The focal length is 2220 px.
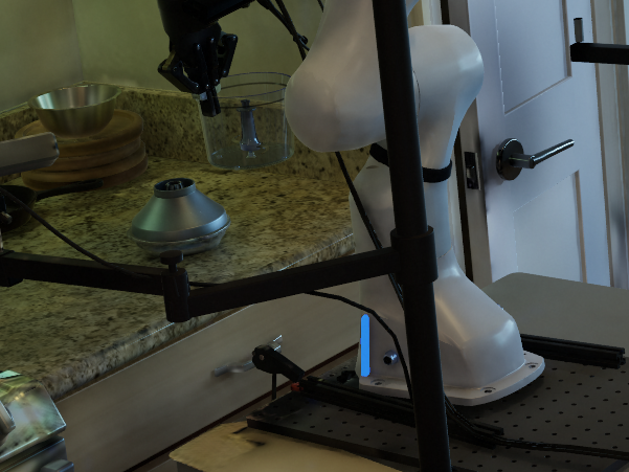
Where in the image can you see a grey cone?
(177, 215)

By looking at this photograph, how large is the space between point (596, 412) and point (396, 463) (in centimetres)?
22.7

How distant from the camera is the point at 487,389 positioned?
2459 millimetres

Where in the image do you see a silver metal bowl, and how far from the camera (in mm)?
(88,111), 3215 mm

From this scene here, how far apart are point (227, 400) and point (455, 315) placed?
473 millimetres

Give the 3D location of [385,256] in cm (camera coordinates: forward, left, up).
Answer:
(218.1, -7.0, -2.1)

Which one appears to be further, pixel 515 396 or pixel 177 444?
pixel 177 444

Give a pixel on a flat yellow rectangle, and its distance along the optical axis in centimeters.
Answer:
(236, 444), 248.2 centimeters

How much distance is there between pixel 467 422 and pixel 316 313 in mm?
603

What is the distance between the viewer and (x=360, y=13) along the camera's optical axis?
7.815ft

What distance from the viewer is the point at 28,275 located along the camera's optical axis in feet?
7.37

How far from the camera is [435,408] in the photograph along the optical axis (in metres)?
2.24

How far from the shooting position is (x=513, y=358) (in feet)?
8.17

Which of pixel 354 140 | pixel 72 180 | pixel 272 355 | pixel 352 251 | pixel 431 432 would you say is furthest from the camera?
pixel 72 180

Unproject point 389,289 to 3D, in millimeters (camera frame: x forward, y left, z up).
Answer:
(2490, -84, -60)

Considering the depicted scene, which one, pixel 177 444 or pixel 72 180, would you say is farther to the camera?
pixel 72 180

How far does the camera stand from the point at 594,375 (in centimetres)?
252.6

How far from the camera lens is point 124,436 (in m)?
2.70

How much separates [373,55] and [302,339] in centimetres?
65.4

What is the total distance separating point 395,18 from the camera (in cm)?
211.0
